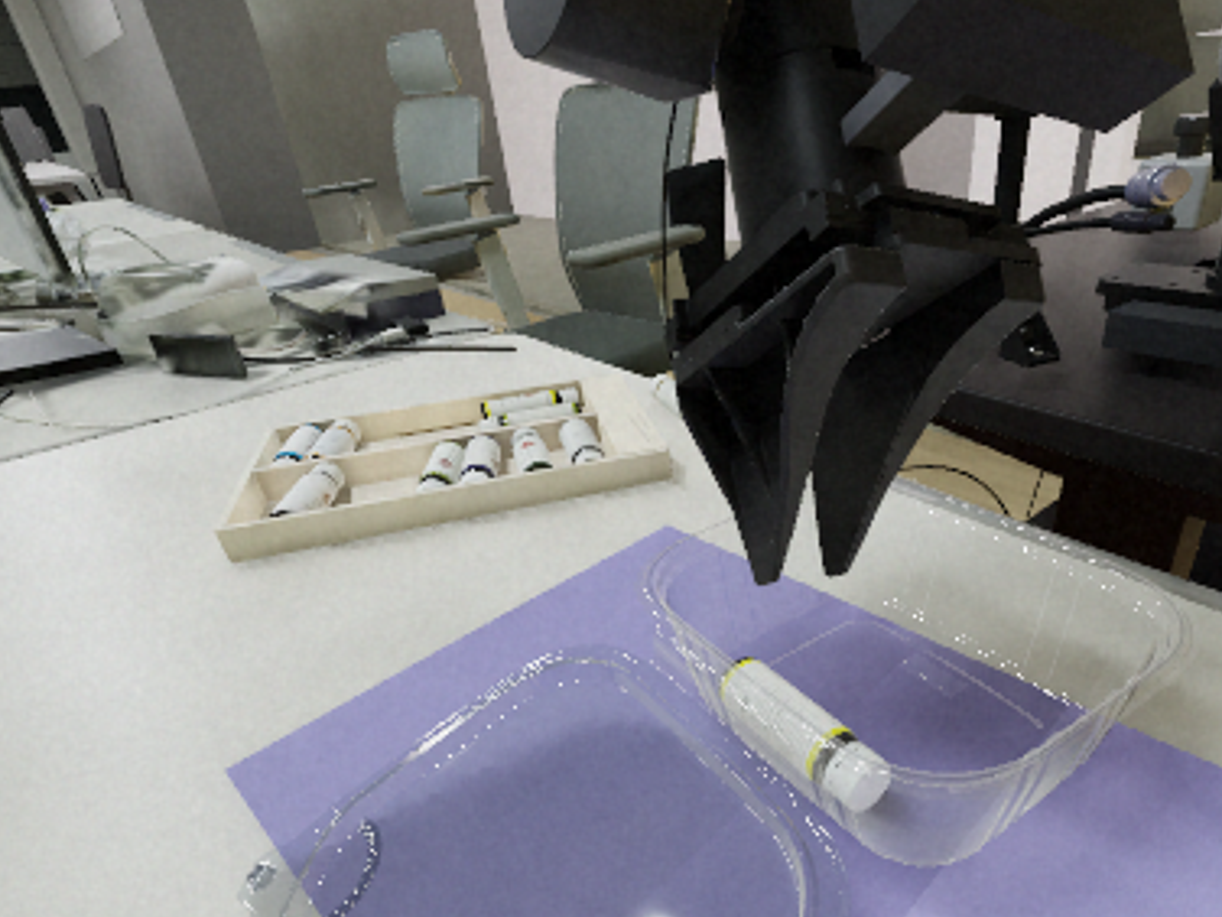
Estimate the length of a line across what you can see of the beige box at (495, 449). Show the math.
Actual span ≈ 28.3 cm
Edge pixels: (230, 499), (649, 420)
Span in pixels = √((649 − 230)² + (499 − 420)²) = 426 px
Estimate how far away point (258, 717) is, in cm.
35.9
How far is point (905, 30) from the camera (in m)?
0.170
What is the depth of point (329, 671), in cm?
38.5
